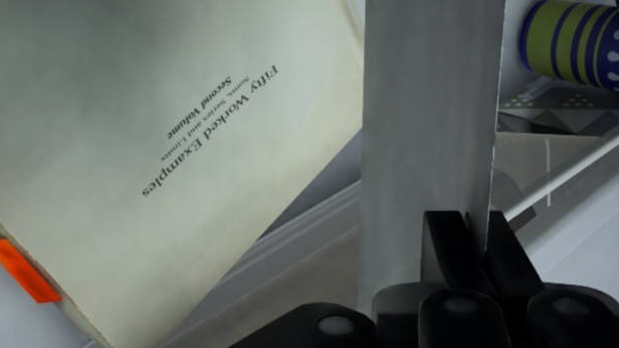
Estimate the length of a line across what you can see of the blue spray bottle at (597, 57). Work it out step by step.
Physical size: about 5.1 cm
Opposite edges: (594, 86), (605, 5)
Apparent size = sqrt((605 - 594)^2 + (86 - 5)^2) = 82 px
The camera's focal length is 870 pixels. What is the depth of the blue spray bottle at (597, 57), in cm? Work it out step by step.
Distance = focal length * physical size / apparent size = 870 * 5.1 / 82 = 54.1 cm
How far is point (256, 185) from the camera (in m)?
0.399
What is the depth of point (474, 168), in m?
0.158
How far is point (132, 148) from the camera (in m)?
0.349
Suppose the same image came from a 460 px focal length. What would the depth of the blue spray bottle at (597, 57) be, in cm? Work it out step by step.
Distance = focal length * physical size / apparent size = 460 * 5.1 / 82 = 28.6 cm
